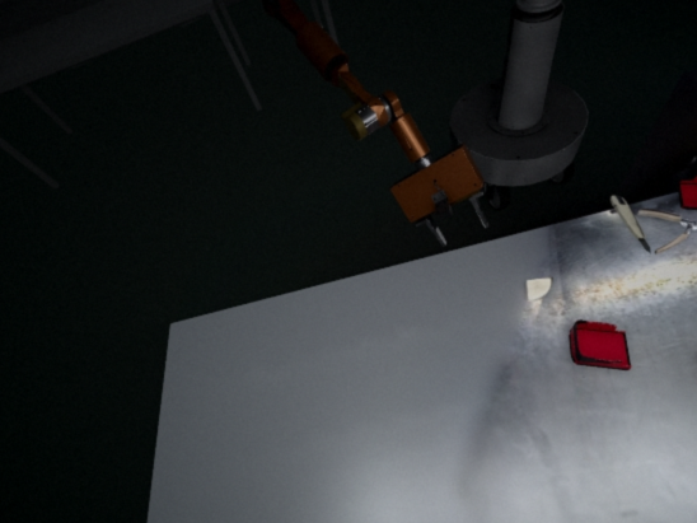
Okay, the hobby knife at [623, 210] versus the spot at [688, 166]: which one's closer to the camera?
the hobby knife at [623, 210]
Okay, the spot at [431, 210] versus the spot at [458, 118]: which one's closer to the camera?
the spot at [431, 210]
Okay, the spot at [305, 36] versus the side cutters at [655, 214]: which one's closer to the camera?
the spot at [305, 36]
